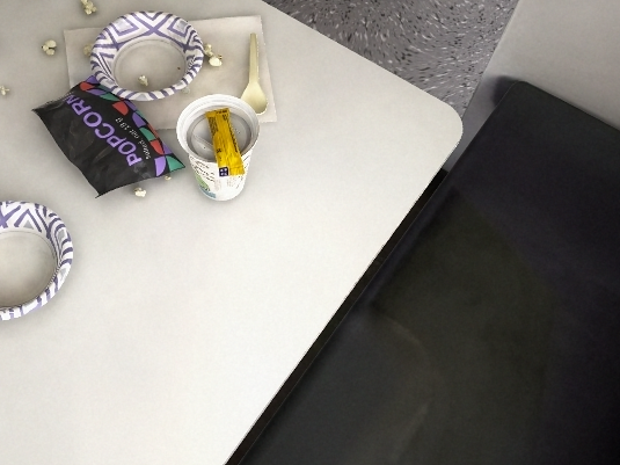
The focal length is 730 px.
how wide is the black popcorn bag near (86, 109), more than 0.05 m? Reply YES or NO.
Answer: YES
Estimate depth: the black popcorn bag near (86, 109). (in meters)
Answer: ~0.913 m
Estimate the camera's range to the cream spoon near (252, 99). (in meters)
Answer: ~0.978 m
